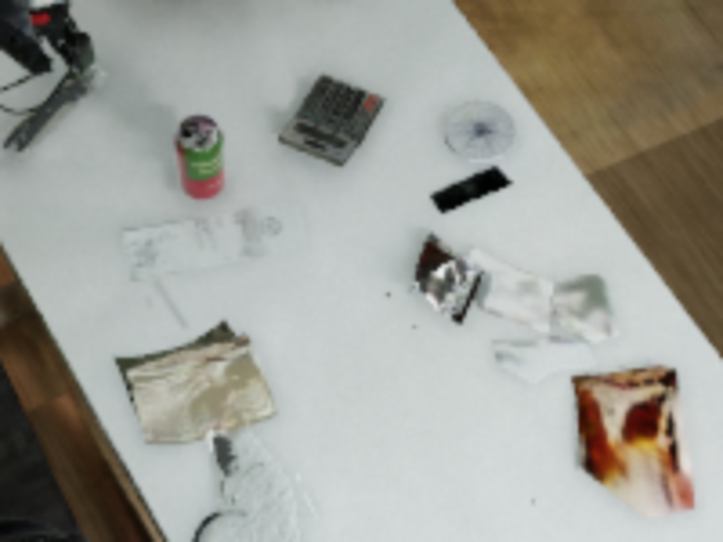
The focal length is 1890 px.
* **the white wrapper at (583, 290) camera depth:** 8.4 feet.
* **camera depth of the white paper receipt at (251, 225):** 8.5 feet.
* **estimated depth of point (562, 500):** 7.9 feet.
